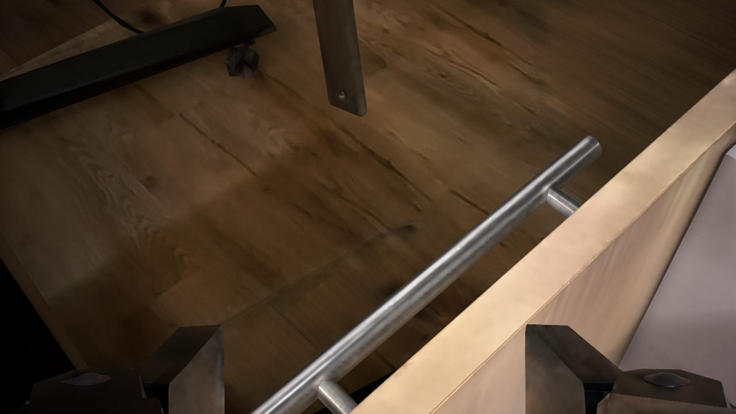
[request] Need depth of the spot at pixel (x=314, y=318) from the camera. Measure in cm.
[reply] 103.2 cm
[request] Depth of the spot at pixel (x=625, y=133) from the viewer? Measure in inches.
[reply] 48.8 in
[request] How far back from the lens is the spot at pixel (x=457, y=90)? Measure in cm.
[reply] 131.6 cm
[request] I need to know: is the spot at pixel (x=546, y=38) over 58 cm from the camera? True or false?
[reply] true
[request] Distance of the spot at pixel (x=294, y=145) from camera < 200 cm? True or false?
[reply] true
